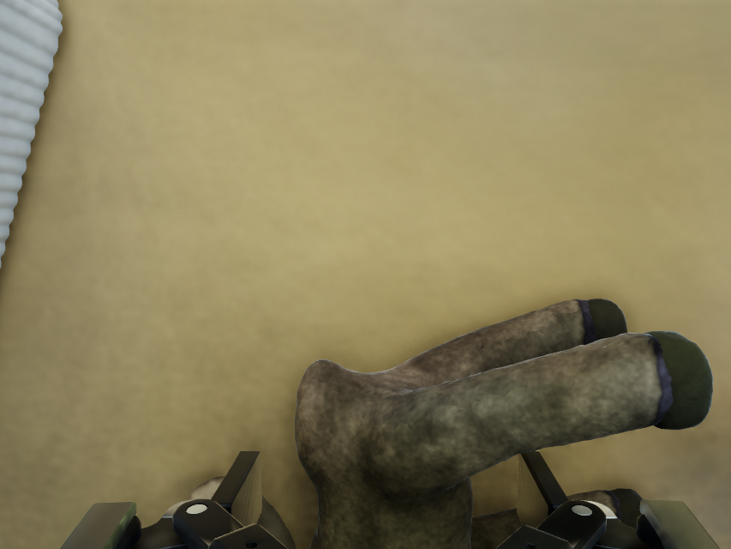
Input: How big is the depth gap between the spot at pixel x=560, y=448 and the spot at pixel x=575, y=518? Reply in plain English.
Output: The spot at pixel x=560, y=448 is 7.3 centimeters farther back.
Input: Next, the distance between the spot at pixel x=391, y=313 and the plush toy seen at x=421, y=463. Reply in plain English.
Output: That's roughly 6.6 centimeters.
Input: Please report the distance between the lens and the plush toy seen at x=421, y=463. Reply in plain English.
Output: 15.8 centimeters.
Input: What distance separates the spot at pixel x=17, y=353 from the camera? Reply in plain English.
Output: Its depth is about 22.0 centimeters.
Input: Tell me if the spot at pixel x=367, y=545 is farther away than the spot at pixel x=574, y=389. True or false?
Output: True.
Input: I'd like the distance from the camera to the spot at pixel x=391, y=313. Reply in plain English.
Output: That's 21.1 centimeters.
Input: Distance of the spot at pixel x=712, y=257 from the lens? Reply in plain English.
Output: Looks like 20.3 centimeters.
